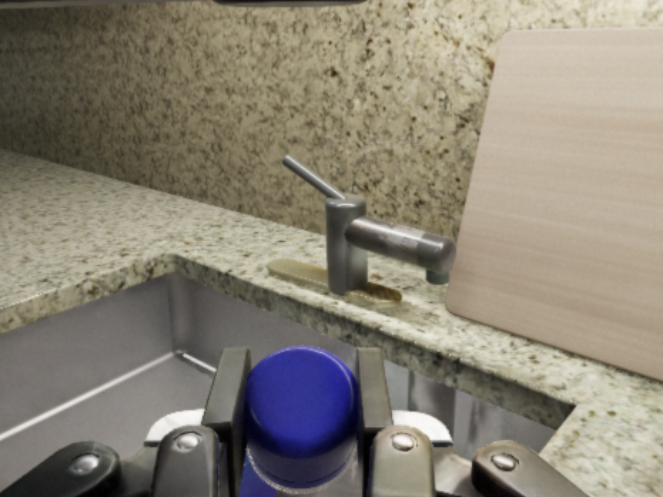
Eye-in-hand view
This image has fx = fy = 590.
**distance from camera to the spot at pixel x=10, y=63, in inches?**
56.5

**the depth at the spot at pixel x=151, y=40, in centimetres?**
102.2

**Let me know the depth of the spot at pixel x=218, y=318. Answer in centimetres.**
82.5

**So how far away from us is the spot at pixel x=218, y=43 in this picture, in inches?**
35.7

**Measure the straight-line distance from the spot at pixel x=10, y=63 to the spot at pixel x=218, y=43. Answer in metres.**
0.827

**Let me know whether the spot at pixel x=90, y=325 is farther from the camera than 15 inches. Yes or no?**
yes

